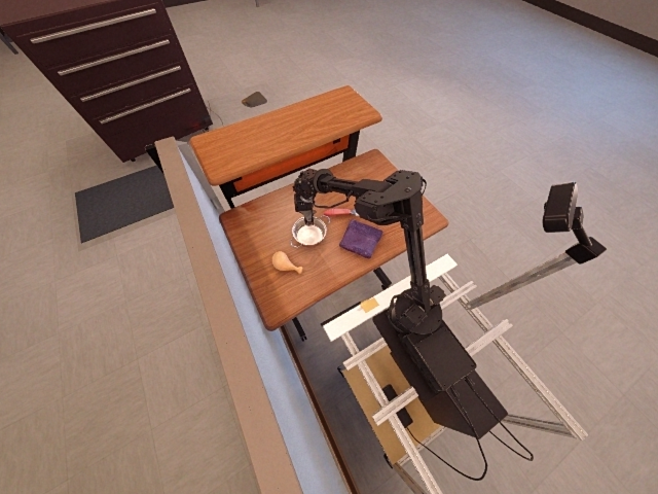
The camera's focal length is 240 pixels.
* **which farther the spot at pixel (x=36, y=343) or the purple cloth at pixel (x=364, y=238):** the spot at pixel (x=36, y=343)
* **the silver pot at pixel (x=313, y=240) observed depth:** 716 mm
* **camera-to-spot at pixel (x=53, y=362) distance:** 1068 mm
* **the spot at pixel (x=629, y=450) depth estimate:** 1017 mm
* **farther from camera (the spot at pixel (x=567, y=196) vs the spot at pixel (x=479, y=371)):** the spot at pixel (x=479, y=371)
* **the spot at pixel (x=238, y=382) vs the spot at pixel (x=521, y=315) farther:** the spot at pixel (x=521, y=315)
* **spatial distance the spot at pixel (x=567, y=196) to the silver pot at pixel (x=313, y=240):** 532 mm
